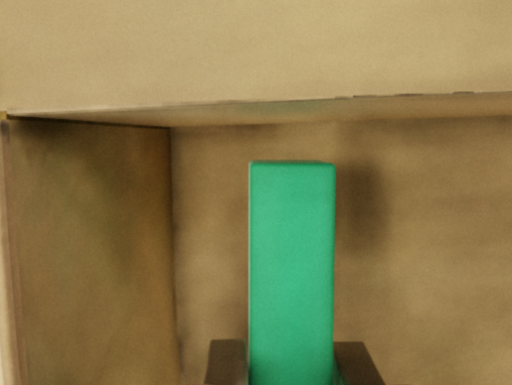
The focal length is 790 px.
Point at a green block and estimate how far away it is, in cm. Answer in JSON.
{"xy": [286, 323], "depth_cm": 13.8}
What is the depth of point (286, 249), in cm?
13.7
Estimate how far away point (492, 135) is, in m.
0.171
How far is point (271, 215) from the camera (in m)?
0.136
